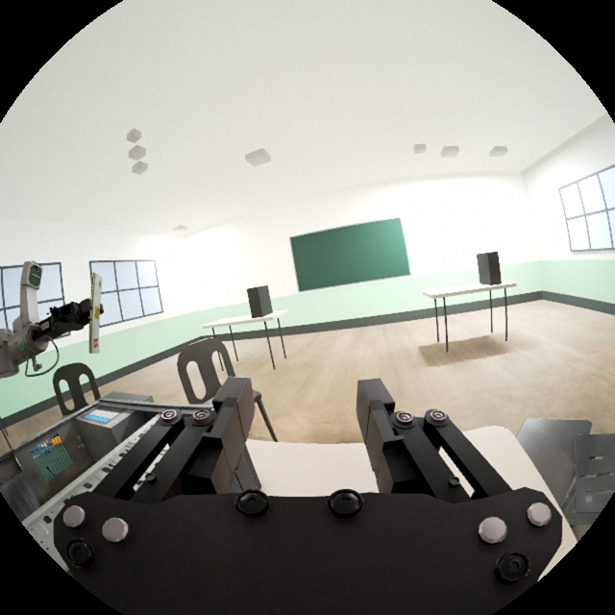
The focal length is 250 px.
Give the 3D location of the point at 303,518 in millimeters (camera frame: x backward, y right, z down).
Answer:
(-29, -1, 34)

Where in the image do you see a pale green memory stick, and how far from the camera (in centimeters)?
(92, 340), 28.0 centimeters

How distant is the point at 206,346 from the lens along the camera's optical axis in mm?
1546

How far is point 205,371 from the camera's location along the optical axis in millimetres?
1483

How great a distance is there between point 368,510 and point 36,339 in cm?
50.9

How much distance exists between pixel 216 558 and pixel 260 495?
0.57 inches

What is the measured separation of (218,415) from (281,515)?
0.037 metres

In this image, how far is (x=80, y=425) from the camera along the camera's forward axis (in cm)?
29.3

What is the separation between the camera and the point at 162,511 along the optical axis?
0.027m

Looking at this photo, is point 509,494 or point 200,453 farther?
point 200,453

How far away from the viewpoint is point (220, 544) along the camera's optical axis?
2.3 centimetres

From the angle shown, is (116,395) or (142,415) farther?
(116,395)

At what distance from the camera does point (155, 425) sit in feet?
0.175

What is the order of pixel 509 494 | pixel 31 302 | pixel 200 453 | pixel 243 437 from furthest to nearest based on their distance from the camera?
pixel 31 302, pixel 243 437, pixel 200 453, pixel 509 494

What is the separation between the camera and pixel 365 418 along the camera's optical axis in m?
0.073

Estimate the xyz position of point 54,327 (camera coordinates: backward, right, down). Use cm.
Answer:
(-24.1, -39.9, 3.1)

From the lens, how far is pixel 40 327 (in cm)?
23.6

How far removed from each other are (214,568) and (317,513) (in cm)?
1.9
